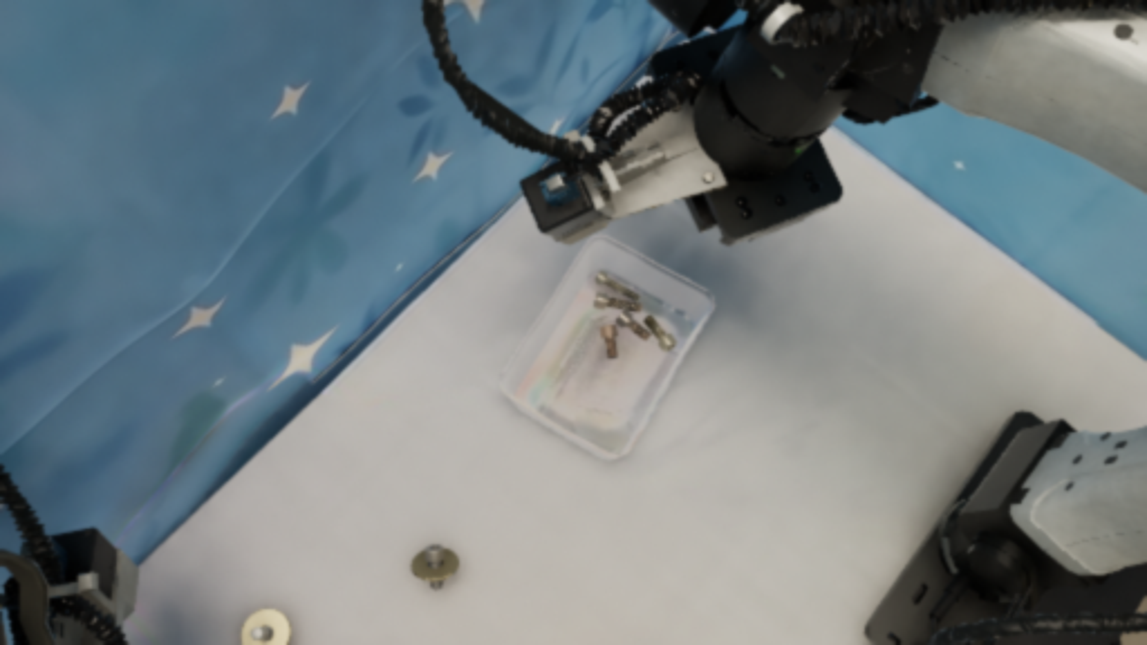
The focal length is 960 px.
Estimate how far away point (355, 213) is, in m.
0.579
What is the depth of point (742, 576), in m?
0.659
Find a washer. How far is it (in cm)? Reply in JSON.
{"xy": [422, 569], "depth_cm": 63.8}
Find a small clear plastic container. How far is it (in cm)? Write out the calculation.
Position in the image: (610, 422)
Edge pixels: (554, 431), (656, 262)
Apparent size = √((656 − 554)² + (431 − 262)²) = 197 px
Actual size ≈ 14.4 cm
Depth = focal length × actual size ÷ apparent size = 960 × 14.4 ÷ 197 = 70.2 cm
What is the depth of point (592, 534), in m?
0.666
